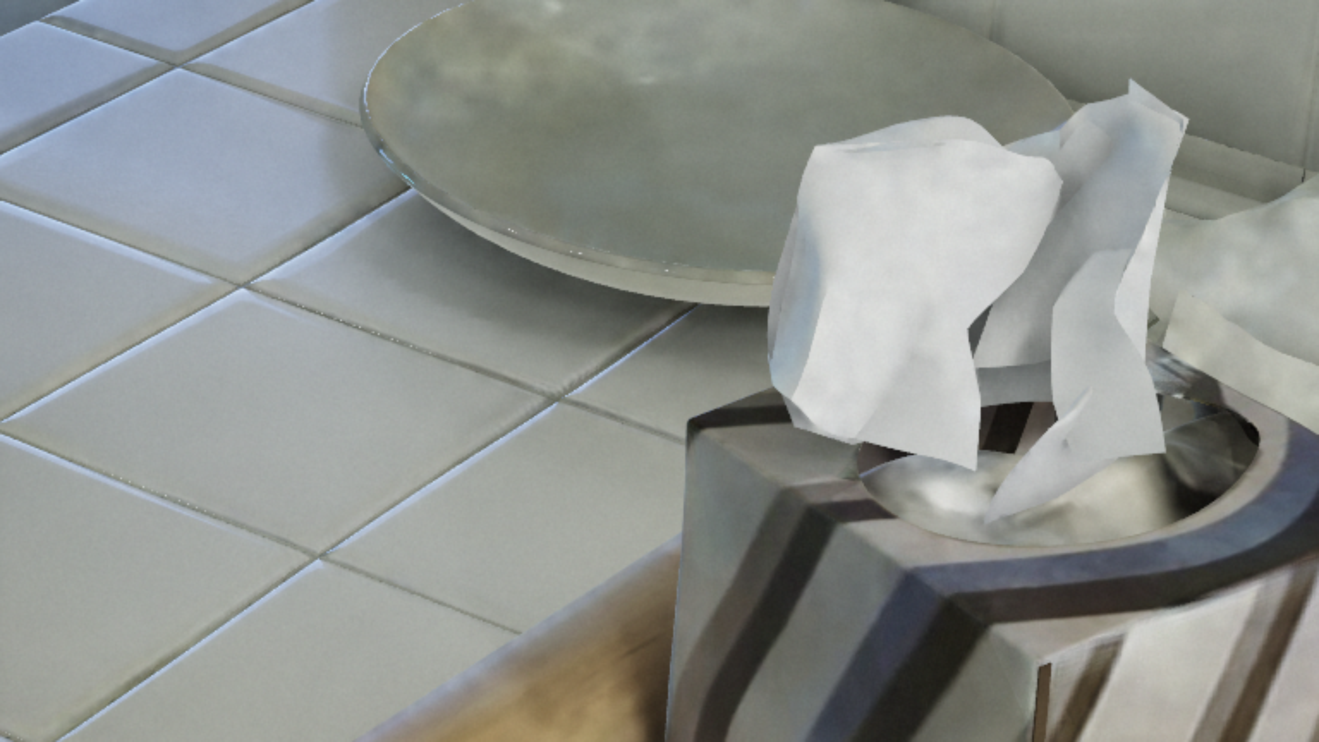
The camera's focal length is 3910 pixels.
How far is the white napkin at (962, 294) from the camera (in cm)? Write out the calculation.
Real size ≈ 7.8 cm
Edges: (772, 282), (1148, 307)
Apparent size = sqrt((1148 - 772)^2 + (307 - 282)^2) = 377 px
Distance from the camera = focal length * real size / apparent size = 3910 * 7.8 / 377 = 80.9 cm
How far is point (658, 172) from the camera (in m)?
1.21
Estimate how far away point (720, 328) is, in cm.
113.6
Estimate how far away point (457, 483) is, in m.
1.05
